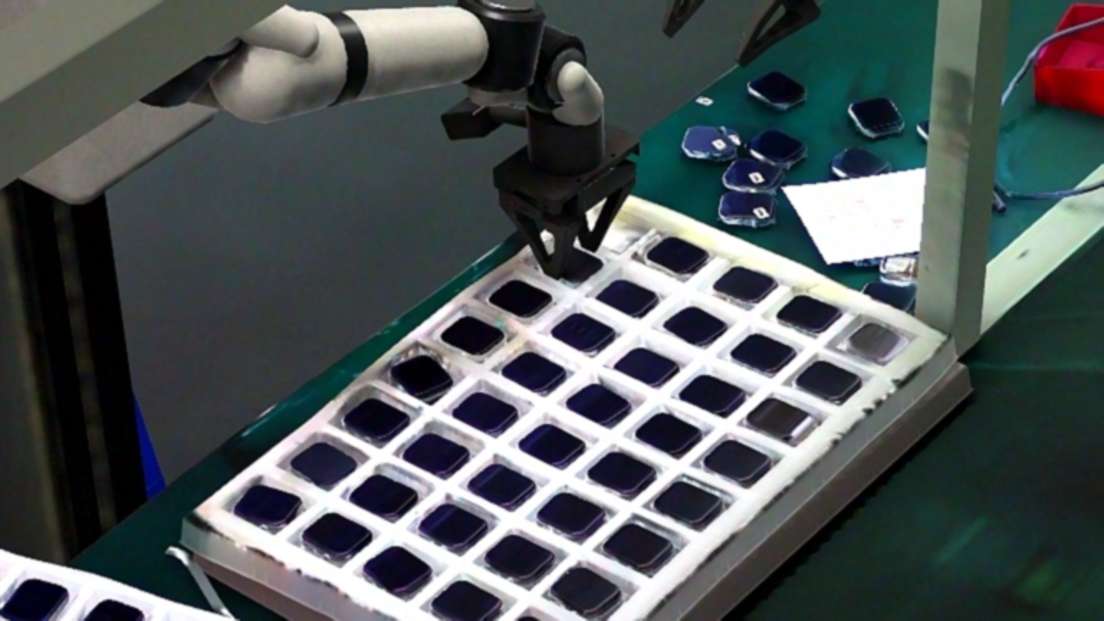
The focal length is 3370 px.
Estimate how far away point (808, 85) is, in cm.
285.8
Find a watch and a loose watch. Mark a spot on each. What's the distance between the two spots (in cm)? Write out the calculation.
Watch: pixel (733, 291), depth ≈ 255.5 cm
Loose watch: pixel (776, 147), depth ≈ 277.0 cm
Difference in the image plane ≈ 12.8 cm
Depth difference = 277.0 - 255.5 = 21.5 cm
Straight-line distance = √(difference in the image plane² + depth difference²) = √(12.8² + 21.5²) = 25.0 cm
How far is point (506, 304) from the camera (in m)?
2.543
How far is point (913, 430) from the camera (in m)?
2.477
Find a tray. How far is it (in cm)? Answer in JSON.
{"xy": [868, 457], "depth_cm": 243.8}
